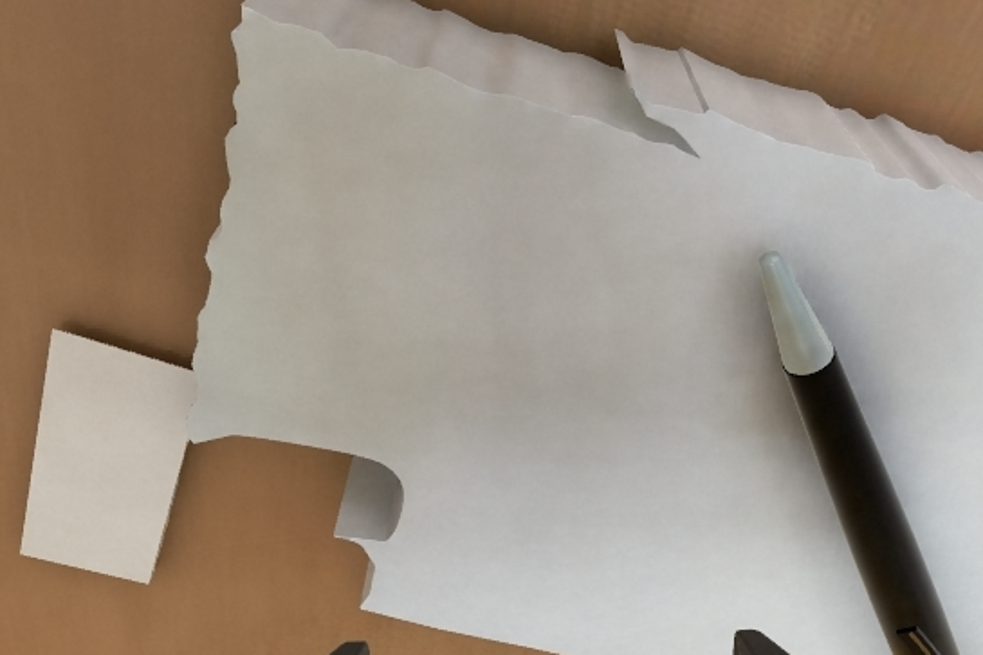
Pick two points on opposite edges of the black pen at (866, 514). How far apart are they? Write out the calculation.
Real span: about 1.1 cm
Opposite edges: (840, 525), (899, 501)
Span in pixels = sqrt((899 - 840)^2 + (525 - 501)^2) = 64 px
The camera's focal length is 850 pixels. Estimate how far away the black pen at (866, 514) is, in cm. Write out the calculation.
Distance = focal length * real span / span in pixels = 850 * 1.1 / 64 = 14.6 cm
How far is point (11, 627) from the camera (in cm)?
21.0
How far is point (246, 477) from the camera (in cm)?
18.3
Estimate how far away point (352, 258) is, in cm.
12.1
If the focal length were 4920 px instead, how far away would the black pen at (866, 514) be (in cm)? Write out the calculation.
Distance = focal length * real span / span in pixels = 4920 * 1.1 / 64 = 84.6 cm
